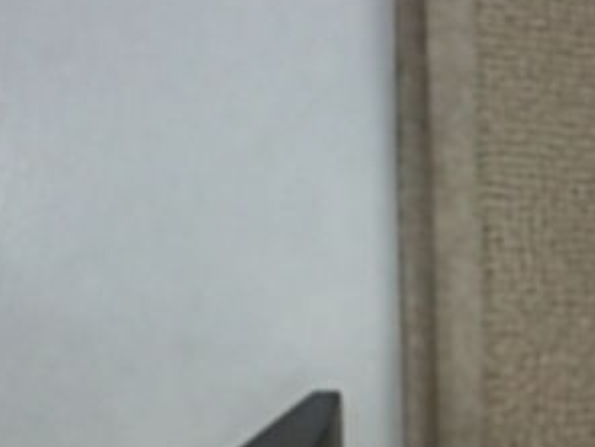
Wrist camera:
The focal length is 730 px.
In this image, the depth of the spot at 405,435 is roughly 14.3cm.
The spot at 421,119 is at a depth of 14.2cm.
The spot at 405,435 and the spot at 421,119 sit about 6.1cm from each other.
As the crow flies, the spot at 583,216 to the spot at 49,190 is 10.1cm.
